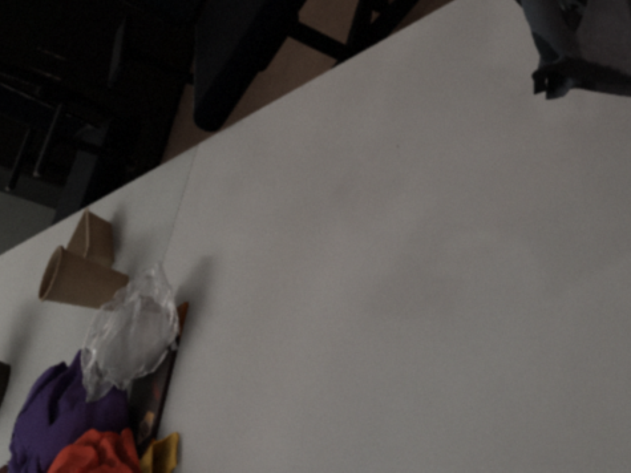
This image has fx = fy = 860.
**the crumpled translucent packaging located at (110,339) broader than 2 inches
Write 1 for yes and 0 for no.**
1

**closer to camera: the crumpled translucent packaging located at (110,339) or the paper cup located at (97,286)?**
the crumpled translucent packaging

**Kindly provide the distance between the crumpled translucent packaging located at (110,339) and the paper cup located at (97,286).**
11.4 inches

